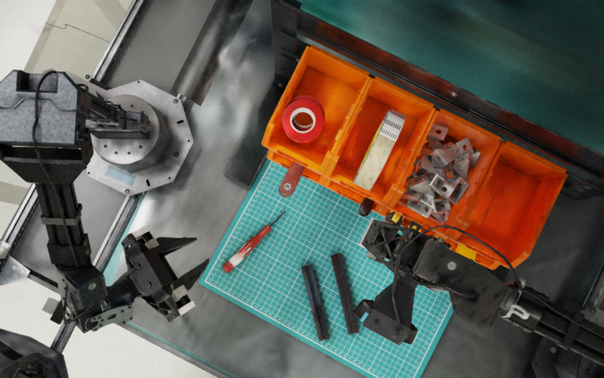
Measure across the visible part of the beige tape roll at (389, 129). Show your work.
Actual size ≈ 12.0 cm
Edges: (361, 187), (398, 112)
Apparent size = √((398 - 361)² + (187 - 112)²) = 84 px
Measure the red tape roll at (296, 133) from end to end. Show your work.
Actual size ≈ 6.2 cm
Edges: (302, 99), (302, 142)
Apparent size = 142 - 99 = 43 px
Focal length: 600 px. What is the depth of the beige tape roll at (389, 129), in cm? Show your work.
Distance = focal length × actual size / apparent size = 600 × 12.0 / 84 = 85.7 cm
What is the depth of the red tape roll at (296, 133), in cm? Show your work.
Distance = focal length × actual size / apparent size = 600 × 6.2 / 43 = 86.5 cm
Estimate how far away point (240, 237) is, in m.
1.138
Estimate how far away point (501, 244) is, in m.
0.925
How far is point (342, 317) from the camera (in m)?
1.125
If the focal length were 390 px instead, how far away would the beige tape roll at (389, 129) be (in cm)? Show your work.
Distance = focal length × actual size / apparent size = 390 × 12.0 / 84 = 55.7 cm
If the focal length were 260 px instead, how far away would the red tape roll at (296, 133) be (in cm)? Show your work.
Distance = focal length × actual size / apparent size = 260 × 6.2 / 43 = 37.5 cm
